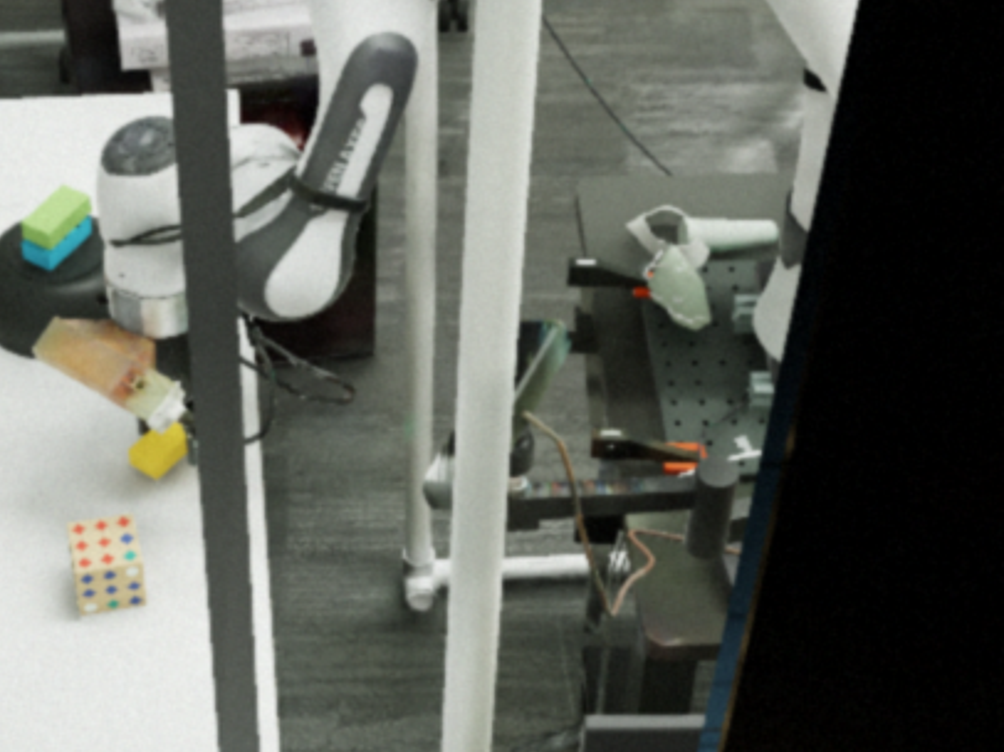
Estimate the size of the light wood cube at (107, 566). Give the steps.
True size ≈ 8.1 cm
Opposite edges: (100, 517), (114, 610)
Size in the image = √((114 − 100)² + (610 − 517)²) = 94 px
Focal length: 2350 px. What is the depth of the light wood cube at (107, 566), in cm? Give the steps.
Distance from the camera = focal length × true size ÷ size in the image = 2350 × 8.1 ÷ 94 = 202.5 cm
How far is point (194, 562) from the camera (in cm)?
205.6
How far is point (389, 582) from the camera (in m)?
3.142
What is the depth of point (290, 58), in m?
3.002
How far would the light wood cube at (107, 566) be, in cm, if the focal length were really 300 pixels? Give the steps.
Distance from the camera = focal length × true size ÷ size in the image = 300 × 8.1 ÷ 94 = 25.9 cm
